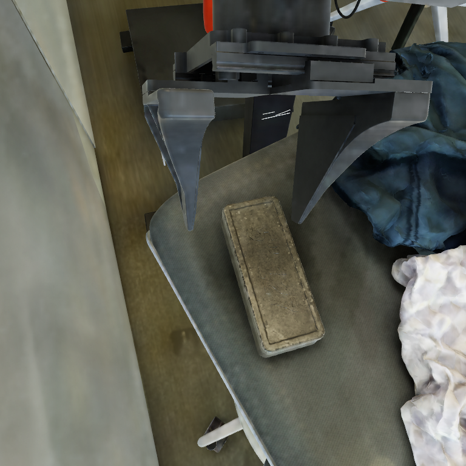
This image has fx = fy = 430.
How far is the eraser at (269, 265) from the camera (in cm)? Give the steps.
Physical size ≈ 12.8 cm
Edge pixels: (250, 200), (293, 349)
Size in the image = √((293 − 250)² + (349 − 200)²) = 155 px
Depth = focal length × physical size ÷ size in the image = 430 × 12.8 ÷ 155 = 35.5 cm
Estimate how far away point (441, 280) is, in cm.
34.2
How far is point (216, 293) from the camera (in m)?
0.359
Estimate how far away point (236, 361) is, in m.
0.342
